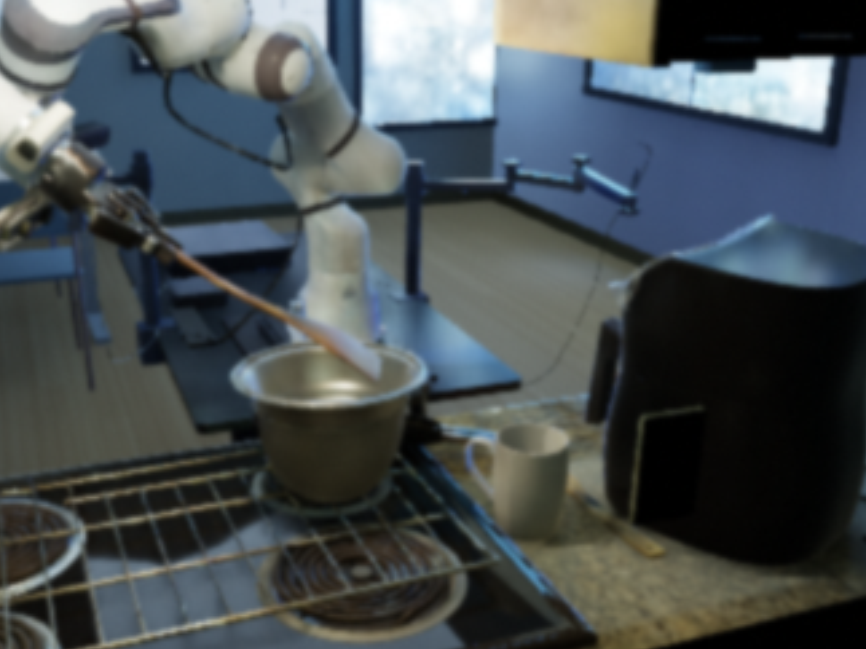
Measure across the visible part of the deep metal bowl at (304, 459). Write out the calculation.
True span: about 16.2 cm
Edge pixels: (265, 451), (399, 447)
Apparent span = sqrt((399 - 265)^2 + (451 - 447)^2) = 134 px
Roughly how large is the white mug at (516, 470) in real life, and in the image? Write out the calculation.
True span: about 14.2 cm
Edge pixels: (516, 423), (516, 539)
Apparent span = 539 - 423 = 116 px
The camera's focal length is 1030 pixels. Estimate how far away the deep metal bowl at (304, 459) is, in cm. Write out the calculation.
Depth = focal length * true span / apparent span = 1030 * 16.2 / 134 = 124.5 cm
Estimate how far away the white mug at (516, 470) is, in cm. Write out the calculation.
Depth = focal length * true span / apparent span = 1030 * 14.2 / 116 = 126.1 cm
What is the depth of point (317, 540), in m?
1.192
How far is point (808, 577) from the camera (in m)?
1.189
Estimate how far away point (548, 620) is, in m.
1.082
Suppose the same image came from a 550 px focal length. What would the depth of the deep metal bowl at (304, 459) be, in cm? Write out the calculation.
Depth = focal length * true span / apparent span = 550 * 16.2 / 134 = 66.5 cm
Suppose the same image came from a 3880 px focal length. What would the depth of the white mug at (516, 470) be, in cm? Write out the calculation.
Depth = focal length * true span / apparent span = 3880 * 14.2 / 116 = 475.0 cm
